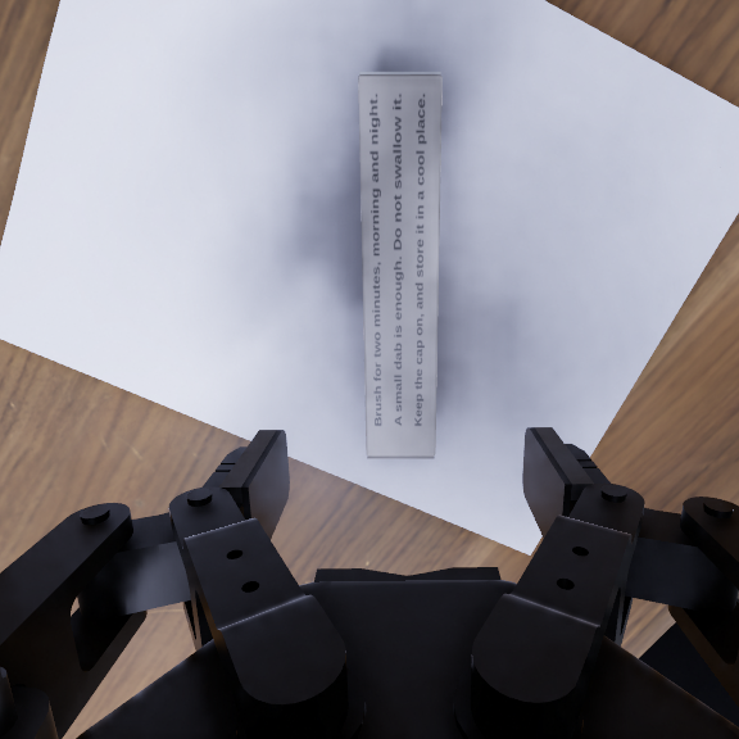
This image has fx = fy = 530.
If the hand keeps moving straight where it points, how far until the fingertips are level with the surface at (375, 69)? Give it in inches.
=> ~3 in
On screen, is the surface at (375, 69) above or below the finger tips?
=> Above
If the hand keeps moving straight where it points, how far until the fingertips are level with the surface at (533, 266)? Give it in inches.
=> ~4 in
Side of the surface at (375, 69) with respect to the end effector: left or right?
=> Left
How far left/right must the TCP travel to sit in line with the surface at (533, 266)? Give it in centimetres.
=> 6 cm to the right
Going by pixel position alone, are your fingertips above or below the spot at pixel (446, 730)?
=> Above
